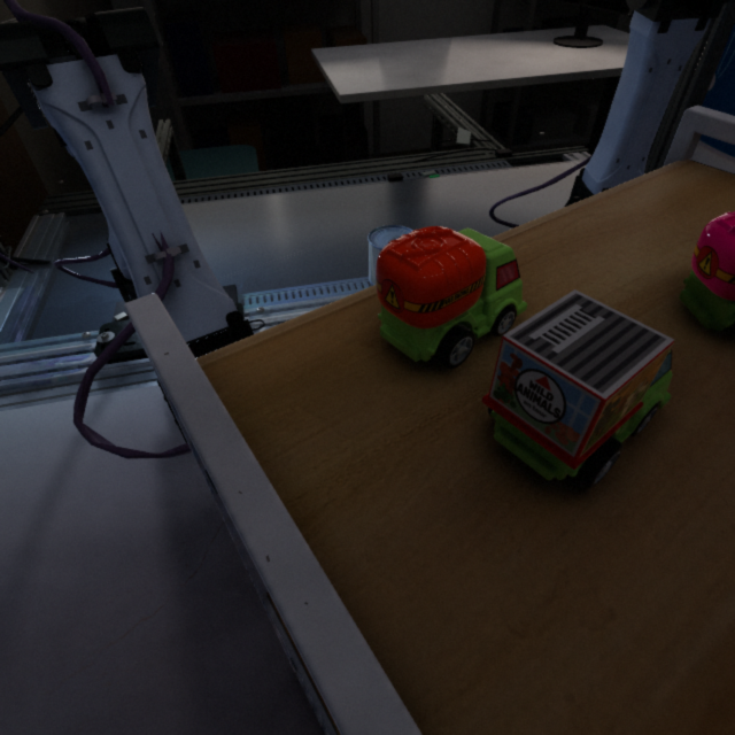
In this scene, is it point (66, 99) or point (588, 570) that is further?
point (66, 99)

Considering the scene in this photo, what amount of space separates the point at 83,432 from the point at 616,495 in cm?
25.5

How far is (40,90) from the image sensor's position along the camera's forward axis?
288 mm

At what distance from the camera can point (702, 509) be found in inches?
4.67

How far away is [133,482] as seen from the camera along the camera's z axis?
534 millimetres

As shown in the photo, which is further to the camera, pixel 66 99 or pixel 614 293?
pixel 66 99

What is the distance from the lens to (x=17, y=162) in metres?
1.214

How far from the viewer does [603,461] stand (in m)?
0.114

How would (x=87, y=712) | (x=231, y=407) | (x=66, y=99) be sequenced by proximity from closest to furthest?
1. (x=231, y=407)
2. (x=66, y=99)
3. (x=87, y=712)

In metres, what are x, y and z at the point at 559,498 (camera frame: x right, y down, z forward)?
(0.048, 0.033, 0.122)

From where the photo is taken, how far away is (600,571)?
0.109 m

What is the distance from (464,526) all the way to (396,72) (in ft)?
6.674

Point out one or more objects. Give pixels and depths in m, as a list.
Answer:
- toy car (585, 380): 0.098 m

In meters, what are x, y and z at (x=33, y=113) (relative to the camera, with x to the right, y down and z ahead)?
(-0.230, -0.175, 0.337)

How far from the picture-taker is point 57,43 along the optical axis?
33.5 cm

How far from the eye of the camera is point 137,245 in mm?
316

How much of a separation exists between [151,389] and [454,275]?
58.9 centimetres

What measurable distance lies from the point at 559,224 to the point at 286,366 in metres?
0.143
